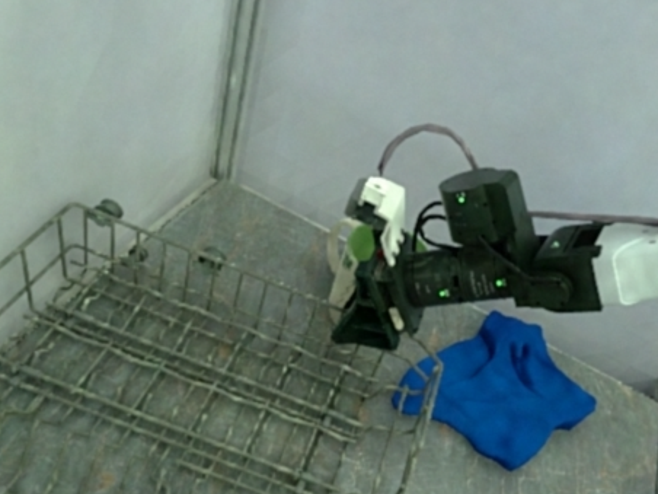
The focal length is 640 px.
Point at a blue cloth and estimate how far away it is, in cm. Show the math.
Location: (508, 402)
Opposite edges: (461, 341), (541, 447)
Apparent size = √((541 - 461)² + (447 - 341)²) = 133 px
Actual size ≈ 17.0 cm
Depth = focal length × actual size / apparent size = 640 × 17.0 / 133 = 81.8 cm
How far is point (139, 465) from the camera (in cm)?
61.3
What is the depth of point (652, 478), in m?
0.815
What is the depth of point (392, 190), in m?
0.618
